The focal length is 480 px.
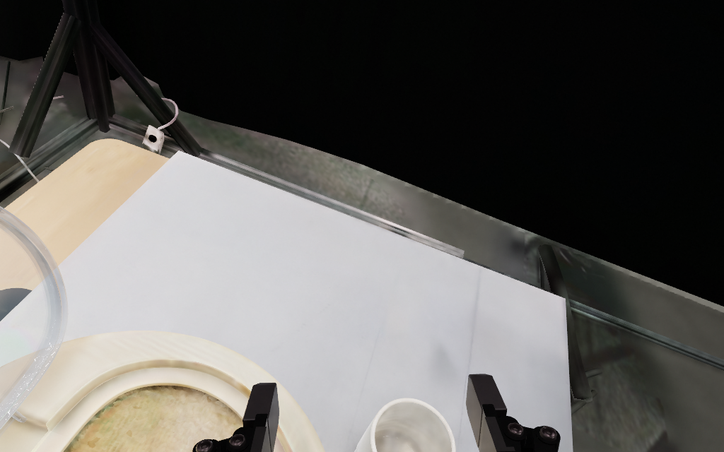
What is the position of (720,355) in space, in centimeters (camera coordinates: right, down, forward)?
(117.1, 42.3, 155.4)

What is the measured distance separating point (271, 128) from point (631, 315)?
1.371 m

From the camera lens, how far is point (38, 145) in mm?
1399

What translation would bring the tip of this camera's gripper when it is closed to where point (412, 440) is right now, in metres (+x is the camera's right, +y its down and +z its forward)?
(0.038, 0.114, 0.213)

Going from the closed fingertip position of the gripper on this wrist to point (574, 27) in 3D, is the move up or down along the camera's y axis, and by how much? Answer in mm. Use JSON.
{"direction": "up", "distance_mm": 555}

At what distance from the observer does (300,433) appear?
236 millimetres

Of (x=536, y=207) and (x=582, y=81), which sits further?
(x=536, y=207)

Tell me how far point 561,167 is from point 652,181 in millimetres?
262

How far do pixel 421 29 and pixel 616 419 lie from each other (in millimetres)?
1179

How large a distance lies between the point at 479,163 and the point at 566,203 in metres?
0.319

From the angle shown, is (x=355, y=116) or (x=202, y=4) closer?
(x=202, y=4)

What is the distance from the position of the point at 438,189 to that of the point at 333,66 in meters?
0.568

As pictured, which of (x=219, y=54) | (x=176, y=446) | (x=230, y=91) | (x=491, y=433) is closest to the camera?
(x=491, y=433)

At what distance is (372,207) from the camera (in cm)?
160.1

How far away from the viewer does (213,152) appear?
1.580m

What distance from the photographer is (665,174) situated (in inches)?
54.91

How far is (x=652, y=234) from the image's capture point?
156.4 centimetres

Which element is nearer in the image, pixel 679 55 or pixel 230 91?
pixel 679 55

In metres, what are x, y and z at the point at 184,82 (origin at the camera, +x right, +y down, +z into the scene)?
(-0.589, -0.477, 1.578)

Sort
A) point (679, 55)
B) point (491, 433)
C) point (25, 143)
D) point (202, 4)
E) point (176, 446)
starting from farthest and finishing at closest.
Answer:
1. point (202, 4)
2. point (25, 143)
3. point (679, 55)
4. point (176, 446)
5. point (491, 433)

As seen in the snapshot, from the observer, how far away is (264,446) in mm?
149

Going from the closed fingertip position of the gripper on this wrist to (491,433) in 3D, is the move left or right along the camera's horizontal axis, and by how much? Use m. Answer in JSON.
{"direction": "right", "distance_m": 0.036}

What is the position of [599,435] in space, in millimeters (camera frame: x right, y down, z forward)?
(615, 542, 1230)

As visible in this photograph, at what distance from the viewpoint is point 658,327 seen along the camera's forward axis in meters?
1.568

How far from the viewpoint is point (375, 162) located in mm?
1703

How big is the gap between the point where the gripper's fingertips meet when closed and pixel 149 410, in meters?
0.128

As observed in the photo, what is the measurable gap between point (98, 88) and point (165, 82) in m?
0.282
